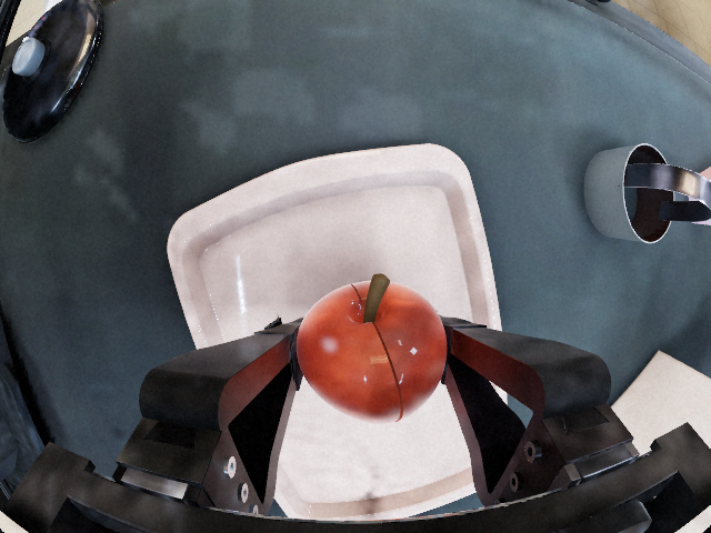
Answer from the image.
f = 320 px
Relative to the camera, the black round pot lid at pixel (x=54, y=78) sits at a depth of 11.5 cm.
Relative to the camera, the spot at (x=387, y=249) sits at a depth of 15.2 cm.
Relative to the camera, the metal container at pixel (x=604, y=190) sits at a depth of 13.5 cm.
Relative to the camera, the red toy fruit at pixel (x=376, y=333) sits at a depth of 9.1 cm.
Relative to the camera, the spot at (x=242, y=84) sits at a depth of 13.8 cm.
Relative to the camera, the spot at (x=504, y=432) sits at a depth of 8.3 cm.
